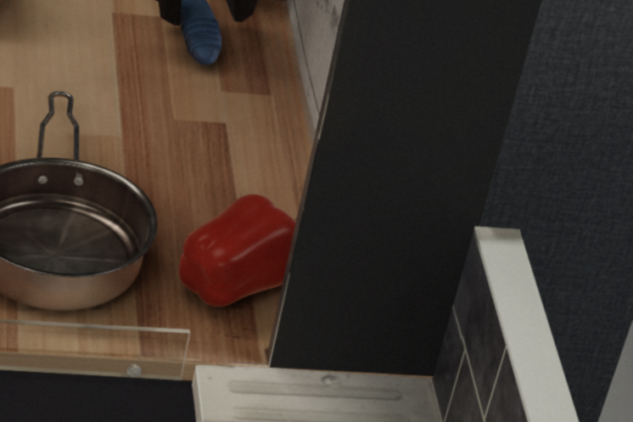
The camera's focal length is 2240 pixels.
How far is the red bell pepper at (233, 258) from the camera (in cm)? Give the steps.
Real span ≈ 6.1 cm
Edge pixels: (223, 306), (248, 194)
Span in the image = √((248 − 223)² + (306 − 194)²) = 115 px
Depth = focal length × real span ÷ span in the image = 2240 × 6.1 ÷ 115 = 118.8 cm
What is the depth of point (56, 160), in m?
1.180
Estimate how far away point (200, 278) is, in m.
1.134
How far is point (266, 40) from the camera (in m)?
1.353
